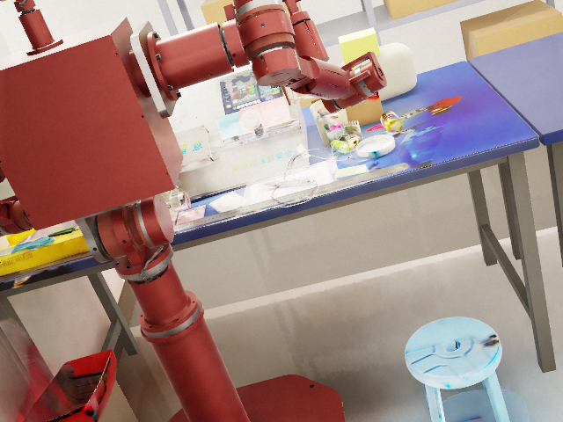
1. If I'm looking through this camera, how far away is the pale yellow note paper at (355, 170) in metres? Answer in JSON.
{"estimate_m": 1.69}
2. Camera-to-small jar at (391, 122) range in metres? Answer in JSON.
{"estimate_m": 1.80}
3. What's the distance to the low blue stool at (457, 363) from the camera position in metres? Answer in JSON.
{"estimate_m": 1.67}
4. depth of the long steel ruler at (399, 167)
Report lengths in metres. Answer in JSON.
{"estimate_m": 1.63}
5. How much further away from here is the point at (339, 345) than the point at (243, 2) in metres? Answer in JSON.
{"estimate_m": 1.14}
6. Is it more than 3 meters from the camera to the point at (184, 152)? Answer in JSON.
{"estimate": false}
